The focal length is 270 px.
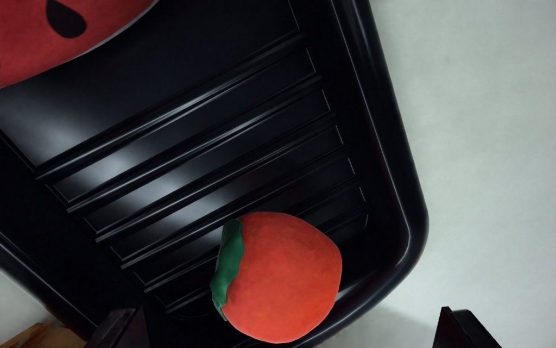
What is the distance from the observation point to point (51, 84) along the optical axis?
0.101 m

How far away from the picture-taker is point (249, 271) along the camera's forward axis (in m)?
0.093

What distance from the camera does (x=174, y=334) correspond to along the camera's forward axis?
139 millimetres

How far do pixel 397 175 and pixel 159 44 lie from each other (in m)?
0.104

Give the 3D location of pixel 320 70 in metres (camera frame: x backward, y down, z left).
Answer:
(-0.114, -0.044, -0.018)

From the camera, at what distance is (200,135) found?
4.58 inches

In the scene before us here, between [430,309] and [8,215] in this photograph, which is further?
[430,309]

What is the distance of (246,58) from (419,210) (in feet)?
0.315

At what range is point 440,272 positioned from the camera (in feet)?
0.579

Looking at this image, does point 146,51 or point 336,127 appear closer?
point 146,51

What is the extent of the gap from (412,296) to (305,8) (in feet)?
0.593

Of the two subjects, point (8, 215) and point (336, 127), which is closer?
point (8, 215)

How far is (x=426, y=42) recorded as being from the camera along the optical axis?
12.4 centimetres

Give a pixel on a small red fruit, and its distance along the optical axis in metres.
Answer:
(260, 281), 0.092 metres

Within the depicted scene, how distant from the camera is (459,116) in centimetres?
14.0

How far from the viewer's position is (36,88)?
10.0 centimetres

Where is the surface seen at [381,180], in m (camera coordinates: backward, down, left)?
(-0.111, 0.003, -0.042)

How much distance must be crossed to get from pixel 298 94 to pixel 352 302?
9.9cm
